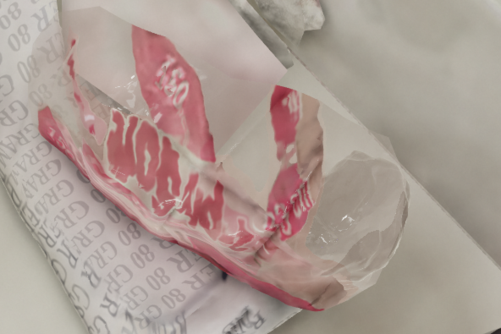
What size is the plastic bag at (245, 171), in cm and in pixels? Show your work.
Real size ≈ 25.6 cm
Endpoints: (31, 57), (395, 252)
Apparent size = √((395 - 31)² + (252 - 57)²) = 413 px
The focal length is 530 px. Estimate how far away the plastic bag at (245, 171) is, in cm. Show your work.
Depth = focal length · real size / apparent size = 530 · 25.6 / 413 = 32.9 cm
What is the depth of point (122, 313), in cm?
35.1
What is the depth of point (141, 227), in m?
0.357
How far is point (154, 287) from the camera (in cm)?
35.1
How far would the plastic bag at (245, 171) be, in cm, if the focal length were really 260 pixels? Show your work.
Depth = focal length · real size / apparent size = 260 · 25.6 / 413 = 16.1 cm
